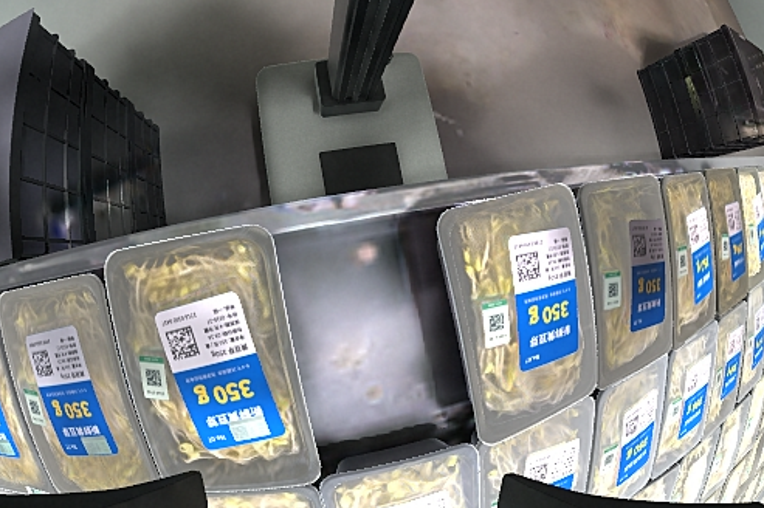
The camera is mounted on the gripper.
Gripper-to-spot at pixel x=436, y=209 alignment offset, please. Reply in plain English.
To aim the arm at the spot at pixel x=436, y=209, jog it 2.5in to the right and 4.1in up.
Horizontal alignment with the spot at pixel x=419, y=356 requires moving which way, left or right? Reply in plain English.
The lateral correction needed for the spot at pixel x=419, y=356 is to the right.
Do you know how far the fingertips are from the spot at pixel x=211, y=448? Reply in plain English.
Distance from the claw tips to the spot at pixel x=211, y=448 is estimated at 6.5in.
From this vantage point, how far off is the spot at pixel x=419, y=356? Reply in plain English.
Looking through the camera, the spot at pixel x=419, y=356 is about 11.1in away.
